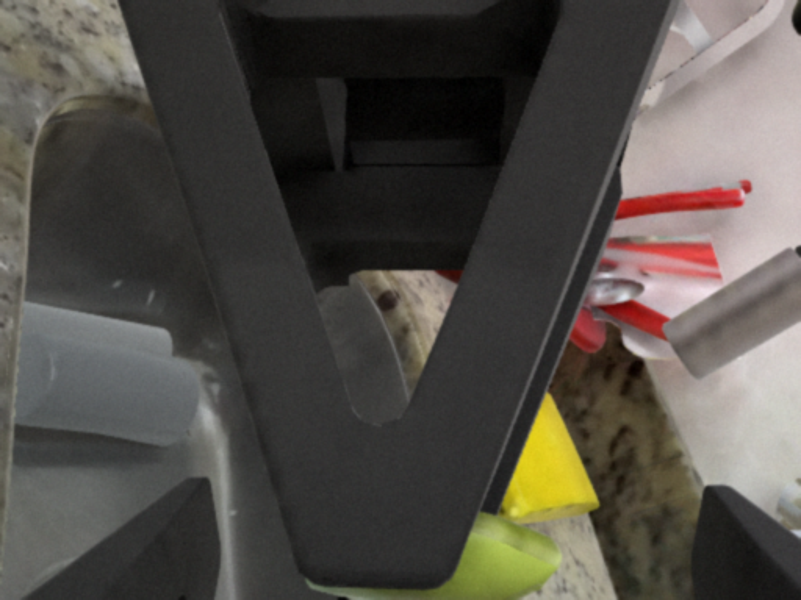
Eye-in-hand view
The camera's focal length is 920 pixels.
Which way should the end effector shift to line up with the surface at [532, 392], left or right?
Right
To reach the surface at [258, 78], how far do I go left or right, up or down, forward or back? In millimetres, please.
25 millimetres left / 50 millimetres up / 21 millimetres forward
in gripper frame, up/down to the surface at [532, 392]? In millimetres, please.
4 millimetres up
